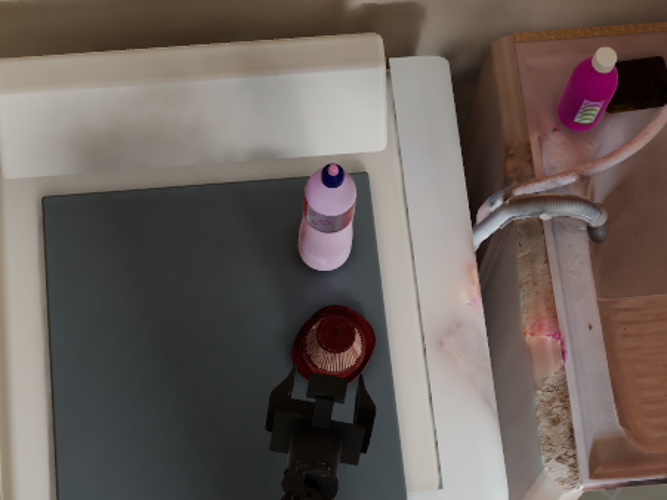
How far off is the red cone filter at 329,329 from whoever took this picture? -> 207 centimetres
what is distance of the magenta bottle at 596,90 to the camera -> 232 centimetres
Any idea how far the magenta bottle at 596,90 is from the pale pink hose at 590,170? -> 12 centimetres
In this picture, how far from the camera is point 83,238? -> 217 centimetres
How far away from the viewer does the pale pink hose at 590,170 sit? -> 237 centimetres
Find the depth of the pink plastic bottle at 326,243. -> 208 centimetres
Depth ordering question: the white washing machine at 51,104 in front of point 607,258 relative to the camera? (yes/no) -> yes
